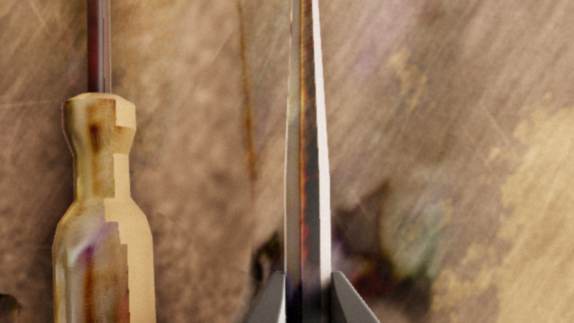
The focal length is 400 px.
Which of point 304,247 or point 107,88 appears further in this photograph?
point 107,88

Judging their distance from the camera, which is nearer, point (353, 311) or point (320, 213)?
point (353, 311)

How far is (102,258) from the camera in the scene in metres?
0.110

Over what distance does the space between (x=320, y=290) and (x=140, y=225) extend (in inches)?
2.26

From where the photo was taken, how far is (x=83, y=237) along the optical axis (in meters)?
0.110

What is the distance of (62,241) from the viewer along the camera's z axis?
111 millimetres

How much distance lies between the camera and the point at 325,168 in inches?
4.22

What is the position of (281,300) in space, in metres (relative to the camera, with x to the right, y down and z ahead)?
(-0.001, 0.031, 0.090)

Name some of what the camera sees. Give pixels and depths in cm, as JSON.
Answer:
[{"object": "amber handled screwdriver", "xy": [108, 257], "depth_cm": 11.1}, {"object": "pointed metal bar", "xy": [301, 167], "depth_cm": 10.4}]

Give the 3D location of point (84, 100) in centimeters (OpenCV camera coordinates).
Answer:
(-5.9, -1.8, 11.5)

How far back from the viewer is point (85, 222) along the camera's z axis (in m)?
0.111

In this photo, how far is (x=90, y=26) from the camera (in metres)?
0.125

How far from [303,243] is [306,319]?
19 millimetres

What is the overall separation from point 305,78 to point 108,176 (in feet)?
0.212

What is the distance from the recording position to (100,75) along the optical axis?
12.3cm

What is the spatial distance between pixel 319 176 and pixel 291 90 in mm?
25

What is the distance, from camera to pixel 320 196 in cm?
10.5
